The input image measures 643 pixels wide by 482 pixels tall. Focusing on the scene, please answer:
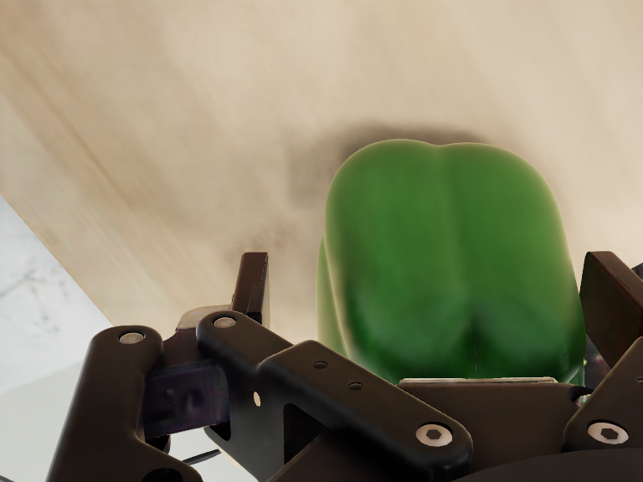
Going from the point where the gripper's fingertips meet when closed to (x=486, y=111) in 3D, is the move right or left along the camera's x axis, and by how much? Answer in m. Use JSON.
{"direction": "right", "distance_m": 0.020}

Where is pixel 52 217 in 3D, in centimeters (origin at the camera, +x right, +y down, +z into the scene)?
(-8.4, -0.7, 23.0)

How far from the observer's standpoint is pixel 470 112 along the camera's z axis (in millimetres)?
218

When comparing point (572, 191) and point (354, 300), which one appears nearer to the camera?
point (354, 300)

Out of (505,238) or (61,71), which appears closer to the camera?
(505,238)

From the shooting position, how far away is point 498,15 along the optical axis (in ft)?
0.683

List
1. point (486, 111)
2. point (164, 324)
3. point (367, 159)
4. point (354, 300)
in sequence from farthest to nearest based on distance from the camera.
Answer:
point (164, 324) → point (486, 111) → point (367, 159) → point (354, 300)

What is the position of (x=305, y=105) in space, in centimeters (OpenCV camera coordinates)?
(-0.5, -4.0, 21.8)

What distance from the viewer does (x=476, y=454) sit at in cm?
11.8

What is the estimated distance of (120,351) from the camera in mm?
142

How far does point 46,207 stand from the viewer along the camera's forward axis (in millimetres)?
229

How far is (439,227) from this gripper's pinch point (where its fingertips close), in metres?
0.040

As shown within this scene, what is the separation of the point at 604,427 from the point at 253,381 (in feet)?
0.201

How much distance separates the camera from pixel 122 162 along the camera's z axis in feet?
0.734

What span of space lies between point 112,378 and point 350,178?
0.085m

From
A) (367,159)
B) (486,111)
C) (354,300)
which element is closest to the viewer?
(354,300)

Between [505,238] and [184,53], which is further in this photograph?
[184,53]

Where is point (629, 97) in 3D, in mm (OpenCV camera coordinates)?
(90, -42, 217)

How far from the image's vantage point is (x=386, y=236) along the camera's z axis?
0.564 feet

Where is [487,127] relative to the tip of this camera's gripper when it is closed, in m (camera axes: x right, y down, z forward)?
(0.021, -0.041, 0.008)

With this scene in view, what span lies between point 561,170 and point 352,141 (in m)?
0.064

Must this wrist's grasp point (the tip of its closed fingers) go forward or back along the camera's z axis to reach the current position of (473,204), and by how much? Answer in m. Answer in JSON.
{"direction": "back", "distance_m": 0.032}

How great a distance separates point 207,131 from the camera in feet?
0.723

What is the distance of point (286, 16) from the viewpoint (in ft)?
0.683

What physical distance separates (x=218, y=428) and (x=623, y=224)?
145mm

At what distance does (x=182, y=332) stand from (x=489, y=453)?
0.237 feet

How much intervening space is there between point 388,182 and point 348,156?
0.135 feet
